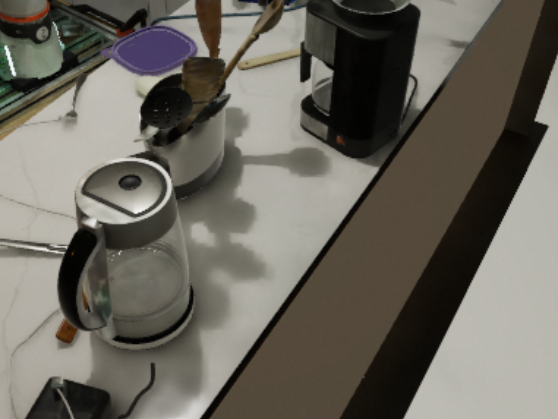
Is the glass kettle at (141, 229) at a shallower depth than the point at (276, 113)?
[1] Yes [2] No
1
Is the purple container lid at (160, 43) at a shallower depth than the coffee maker at (352, 54)?
[1] Yes [2] No
2
Is the point at (221, 85) at a shallower depth than the point at (30, 66)?
[1] Yes [2] No
1
